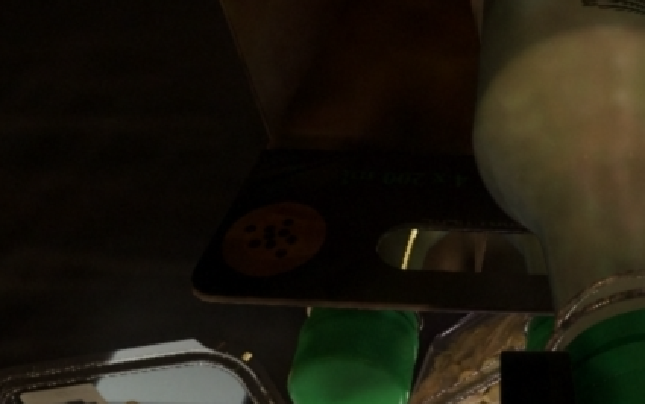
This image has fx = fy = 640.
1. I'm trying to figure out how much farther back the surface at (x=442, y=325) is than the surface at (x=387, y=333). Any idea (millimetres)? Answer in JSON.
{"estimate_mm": 237}
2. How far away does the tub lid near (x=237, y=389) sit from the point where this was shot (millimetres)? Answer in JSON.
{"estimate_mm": 443}
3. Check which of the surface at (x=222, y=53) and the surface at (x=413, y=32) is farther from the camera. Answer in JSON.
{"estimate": "surface at (x=222, y=53)"}
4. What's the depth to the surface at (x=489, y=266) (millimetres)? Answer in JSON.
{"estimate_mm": 203}
